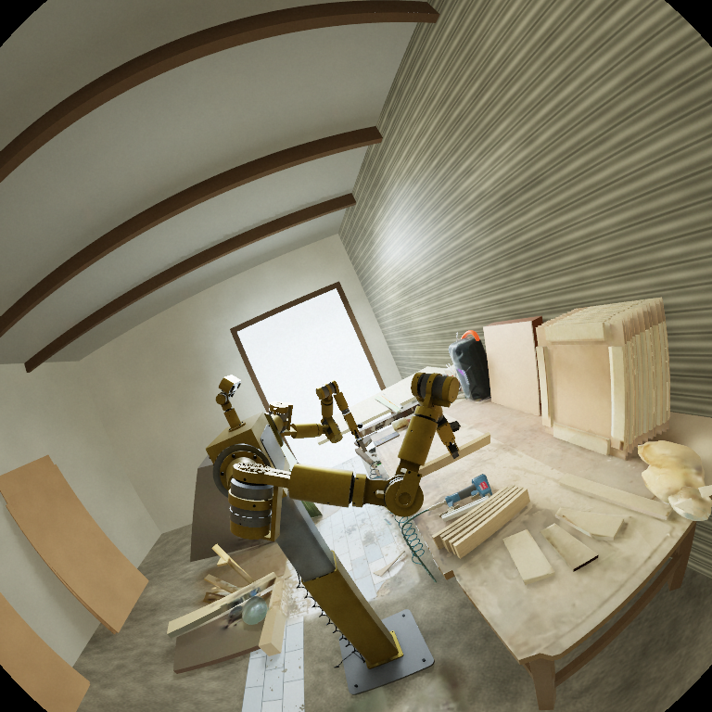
The square panel near (507,355) appears at a camera distance of 1575 mm.
In the depth comparison of the long beige strip near (596,489) and the beige wooden strip near (464,451), the closer one is the long beige strip.
Relative to the camera, point (326,591) sits at a depth of 1058 mm.
Point (559,553) sits 593 mm from the camera.
